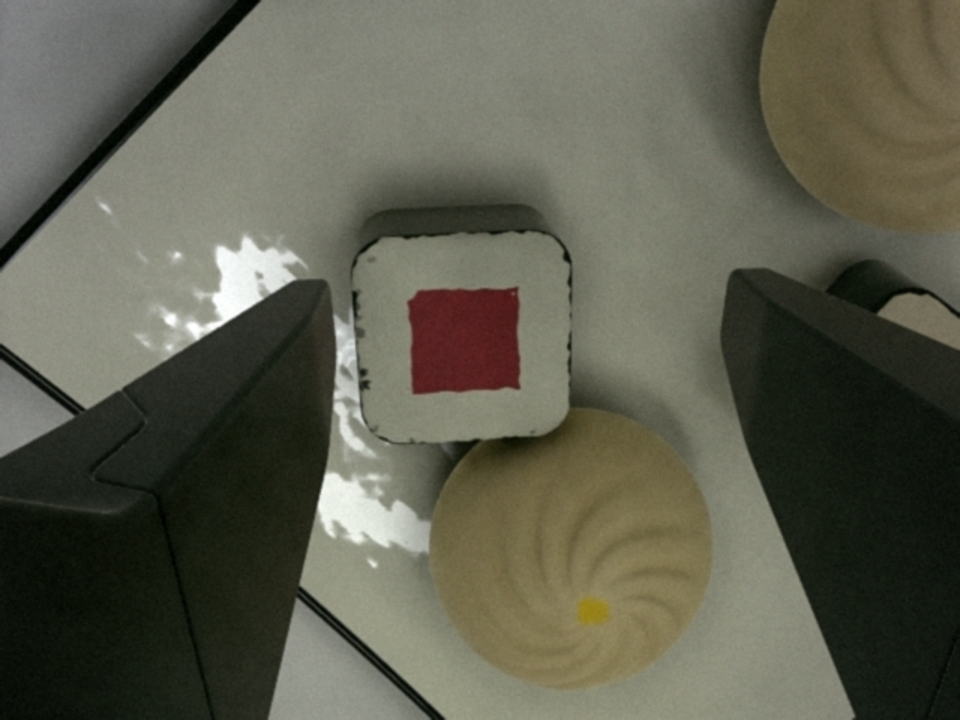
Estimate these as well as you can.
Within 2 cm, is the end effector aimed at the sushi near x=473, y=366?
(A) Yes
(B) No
(B)

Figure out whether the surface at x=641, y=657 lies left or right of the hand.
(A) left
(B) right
(B)

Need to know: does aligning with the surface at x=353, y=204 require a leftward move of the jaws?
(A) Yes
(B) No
(A)

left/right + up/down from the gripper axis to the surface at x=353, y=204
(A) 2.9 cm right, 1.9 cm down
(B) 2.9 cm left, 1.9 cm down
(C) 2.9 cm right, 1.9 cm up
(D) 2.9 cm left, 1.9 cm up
(B)

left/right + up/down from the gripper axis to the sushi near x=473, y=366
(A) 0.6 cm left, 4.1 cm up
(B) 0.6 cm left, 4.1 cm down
(B)

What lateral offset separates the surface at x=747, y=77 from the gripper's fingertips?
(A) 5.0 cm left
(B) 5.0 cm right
(B)

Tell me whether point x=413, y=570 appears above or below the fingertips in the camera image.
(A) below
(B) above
(A)

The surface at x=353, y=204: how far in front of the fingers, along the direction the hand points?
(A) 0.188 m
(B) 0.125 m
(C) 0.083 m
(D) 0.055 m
(C)

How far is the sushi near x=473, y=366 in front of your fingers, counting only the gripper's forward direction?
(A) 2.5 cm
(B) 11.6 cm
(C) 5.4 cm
(C)

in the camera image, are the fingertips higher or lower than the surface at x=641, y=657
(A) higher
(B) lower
(A)

